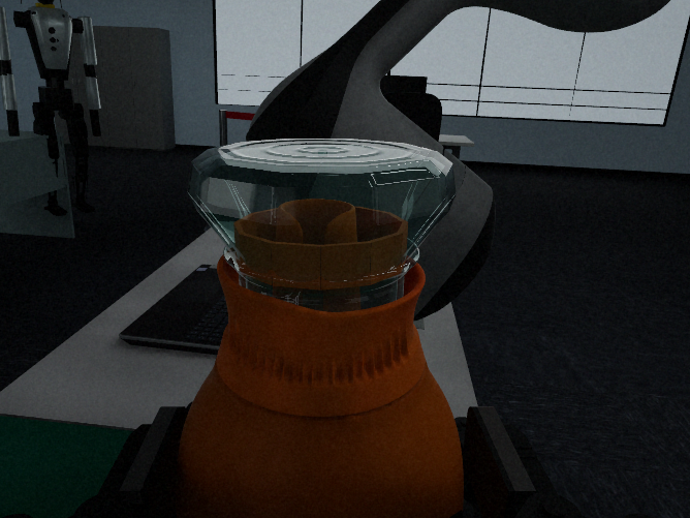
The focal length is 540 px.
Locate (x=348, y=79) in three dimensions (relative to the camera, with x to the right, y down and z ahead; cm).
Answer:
(0.2, -11.0, 33.1)

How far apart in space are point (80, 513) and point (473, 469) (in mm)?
105

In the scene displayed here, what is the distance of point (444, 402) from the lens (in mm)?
143

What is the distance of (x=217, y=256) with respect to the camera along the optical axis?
1283 millimetres

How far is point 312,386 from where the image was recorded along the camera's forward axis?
0.118 metres

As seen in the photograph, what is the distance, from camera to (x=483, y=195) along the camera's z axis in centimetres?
35.5

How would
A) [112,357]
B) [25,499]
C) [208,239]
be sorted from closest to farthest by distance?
[25,499]
[112,357]
[208,239]

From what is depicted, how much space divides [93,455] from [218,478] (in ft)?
1.815

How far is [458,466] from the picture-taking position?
0.137 metres

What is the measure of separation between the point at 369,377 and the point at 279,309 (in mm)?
26

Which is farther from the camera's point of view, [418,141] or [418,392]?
[418,141]

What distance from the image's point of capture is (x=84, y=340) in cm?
84.6

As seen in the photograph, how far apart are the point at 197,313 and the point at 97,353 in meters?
0.175

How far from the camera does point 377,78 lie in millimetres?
346

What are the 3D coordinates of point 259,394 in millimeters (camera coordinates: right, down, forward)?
(-19, 31, 121)

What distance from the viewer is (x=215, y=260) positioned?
4.136 feet

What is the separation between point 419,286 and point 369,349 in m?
0.021

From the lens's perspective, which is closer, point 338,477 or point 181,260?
point 338,477

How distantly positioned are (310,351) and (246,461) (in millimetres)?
31

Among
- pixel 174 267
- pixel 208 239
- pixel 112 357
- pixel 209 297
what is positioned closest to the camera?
pixel 112 357

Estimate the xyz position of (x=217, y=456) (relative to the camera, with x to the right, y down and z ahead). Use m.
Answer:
(-0.030, 0.047, 0.125)

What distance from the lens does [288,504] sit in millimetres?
120

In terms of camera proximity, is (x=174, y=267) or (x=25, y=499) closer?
(x=25, y=499)
